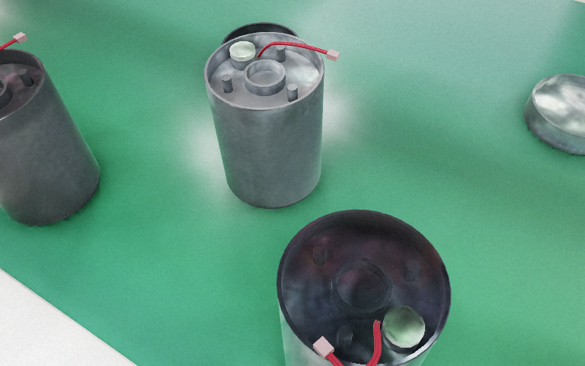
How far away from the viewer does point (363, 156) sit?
0.299 m
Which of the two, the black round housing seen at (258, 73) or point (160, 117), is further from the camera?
point (160, 117)
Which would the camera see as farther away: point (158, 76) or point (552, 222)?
point (158, 76)
